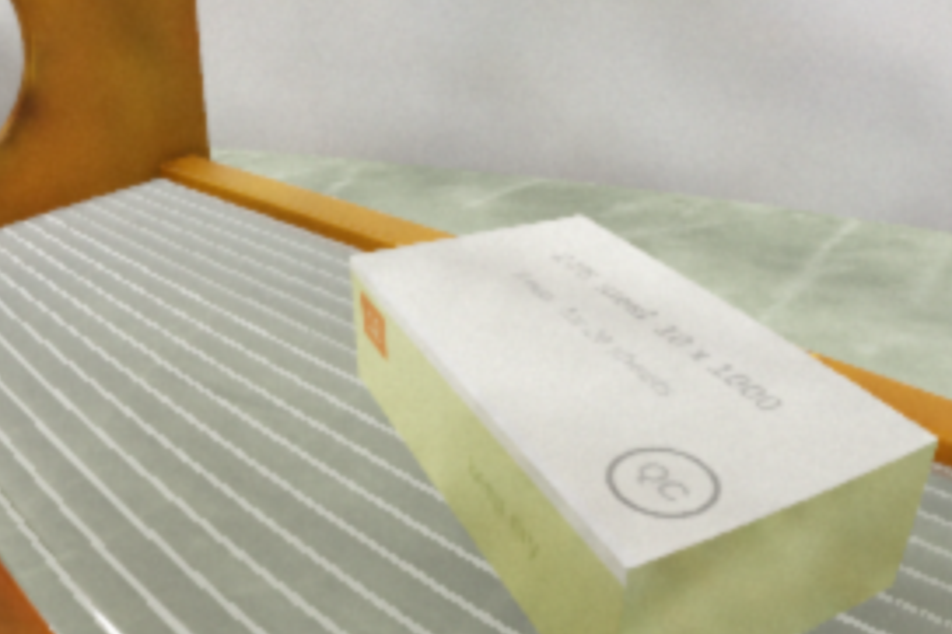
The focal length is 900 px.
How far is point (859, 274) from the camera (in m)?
0.310
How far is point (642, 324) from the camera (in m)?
0.160
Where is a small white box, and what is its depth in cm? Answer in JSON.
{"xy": [614, 492], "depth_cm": 11.6}
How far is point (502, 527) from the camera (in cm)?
13.8
